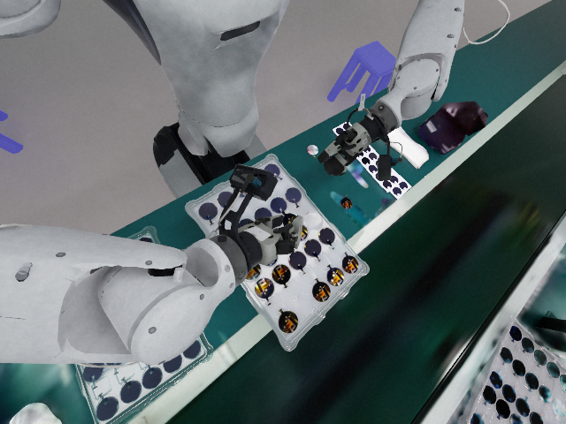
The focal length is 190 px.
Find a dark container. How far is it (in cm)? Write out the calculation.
Location: (451, 117)
Edges: (439, 108), (464, 137)
Size in pixels = √((464 − 439)² + (137 − 108)²) = 38 px
Actual size ≈ 15.3 cm
Depth = focal length × actual size / size in pixels = 190 × 15.3 / 38 = 76.5 cm
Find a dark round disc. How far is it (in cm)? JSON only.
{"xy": [130, 394], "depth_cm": 46.6}
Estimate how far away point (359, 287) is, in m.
0.641
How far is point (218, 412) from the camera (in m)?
0.493
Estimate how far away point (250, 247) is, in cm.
27.2
